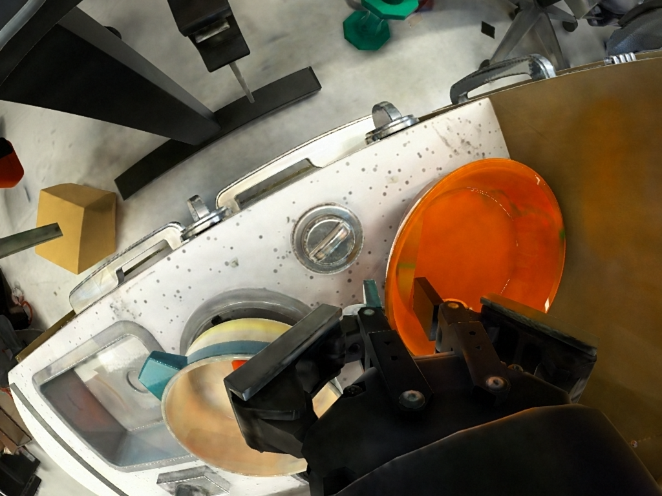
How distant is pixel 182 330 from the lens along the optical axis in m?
0.211

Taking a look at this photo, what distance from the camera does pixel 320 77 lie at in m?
0.688

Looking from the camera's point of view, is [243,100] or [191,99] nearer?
[191,99]

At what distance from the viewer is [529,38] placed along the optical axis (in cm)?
71.9

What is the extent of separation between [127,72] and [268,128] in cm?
52.2

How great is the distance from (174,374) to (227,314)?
75 millimetres

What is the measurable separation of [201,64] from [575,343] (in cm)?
87.9

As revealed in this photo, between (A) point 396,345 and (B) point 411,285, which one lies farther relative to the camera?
(B) point 411,285

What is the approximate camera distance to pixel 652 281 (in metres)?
0.111

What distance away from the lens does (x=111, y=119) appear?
26.5 centimetres

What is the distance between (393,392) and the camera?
71mm

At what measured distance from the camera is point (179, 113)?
1.282ft

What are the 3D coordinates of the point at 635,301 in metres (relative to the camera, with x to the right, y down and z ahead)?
(0.226, 0.040, 0.131)

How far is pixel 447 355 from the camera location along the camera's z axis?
0.307 feet

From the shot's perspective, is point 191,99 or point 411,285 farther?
point 191,99

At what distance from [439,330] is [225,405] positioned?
0.194m

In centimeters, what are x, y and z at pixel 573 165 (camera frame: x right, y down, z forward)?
(17.4, -5.9, 15.4)
